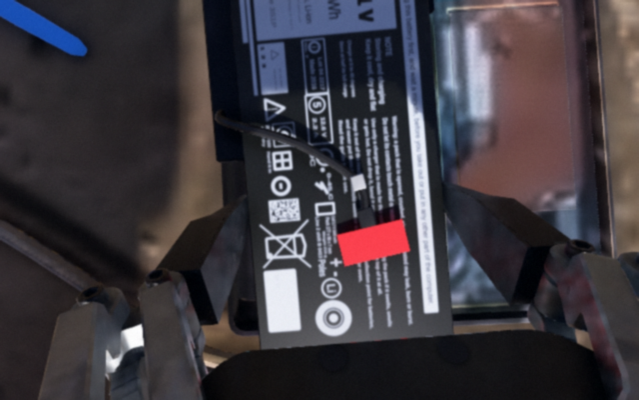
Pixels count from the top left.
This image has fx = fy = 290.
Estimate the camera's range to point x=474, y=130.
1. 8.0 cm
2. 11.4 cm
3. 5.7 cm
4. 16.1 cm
4.

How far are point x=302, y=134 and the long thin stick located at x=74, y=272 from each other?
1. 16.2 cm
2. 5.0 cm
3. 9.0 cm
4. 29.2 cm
1.

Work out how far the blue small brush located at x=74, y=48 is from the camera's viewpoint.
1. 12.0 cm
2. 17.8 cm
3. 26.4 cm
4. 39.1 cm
2.

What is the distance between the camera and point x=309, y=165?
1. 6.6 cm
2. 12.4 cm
2.

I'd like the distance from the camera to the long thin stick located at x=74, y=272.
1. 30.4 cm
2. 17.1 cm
2.

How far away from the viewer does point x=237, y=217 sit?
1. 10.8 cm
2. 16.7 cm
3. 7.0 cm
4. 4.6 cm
1.

